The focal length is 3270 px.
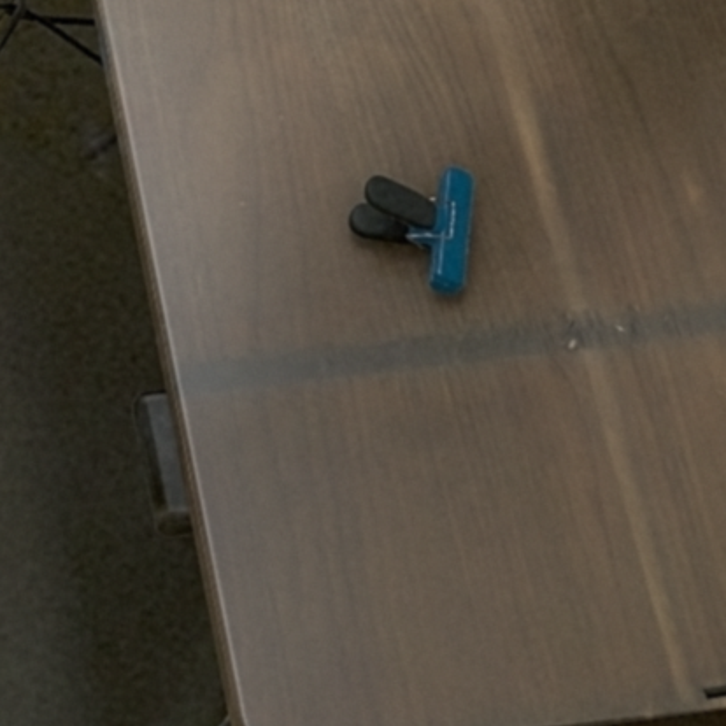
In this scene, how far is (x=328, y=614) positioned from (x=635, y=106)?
37.9 centimetres

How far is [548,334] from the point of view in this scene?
67.64 inches

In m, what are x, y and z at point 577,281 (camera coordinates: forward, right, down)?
(1.740, 0.114, -0.043)

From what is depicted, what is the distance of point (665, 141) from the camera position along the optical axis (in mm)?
1803

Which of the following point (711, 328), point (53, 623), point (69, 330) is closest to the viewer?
point (711, 328)

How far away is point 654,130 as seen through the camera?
180.7 cm

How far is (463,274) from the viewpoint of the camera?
1724mm

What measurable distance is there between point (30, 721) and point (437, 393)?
937 mm

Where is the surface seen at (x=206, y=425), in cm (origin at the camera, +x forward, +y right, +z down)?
(166.3, -8.0, 3.2)

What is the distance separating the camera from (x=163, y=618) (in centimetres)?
260.4

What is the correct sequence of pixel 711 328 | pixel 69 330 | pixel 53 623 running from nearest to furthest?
1. pixel 711 328
2. pixel 53 623
3. pixel 69 330

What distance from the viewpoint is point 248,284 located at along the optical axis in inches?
67.61

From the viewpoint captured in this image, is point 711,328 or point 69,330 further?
point 69,330

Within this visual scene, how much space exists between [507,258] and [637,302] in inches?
2.87

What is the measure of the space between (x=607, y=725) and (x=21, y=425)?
1.187 m

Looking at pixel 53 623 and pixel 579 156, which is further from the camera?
pixel 53 623

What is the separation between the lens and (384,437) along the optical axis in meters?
1.670

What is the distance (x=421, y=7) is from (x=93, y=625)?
88.9 centimetres

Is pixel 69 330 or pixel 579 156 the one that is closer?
pixel 579 156

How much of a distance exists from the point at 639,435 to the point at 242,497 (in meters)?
0.210

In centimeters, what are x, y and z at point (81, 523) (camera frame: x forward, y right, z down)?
(264.7, -22.7, 12.9)

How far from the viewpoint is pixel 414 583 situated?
162.1 centimetres

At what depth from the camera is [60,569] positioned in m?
2.621
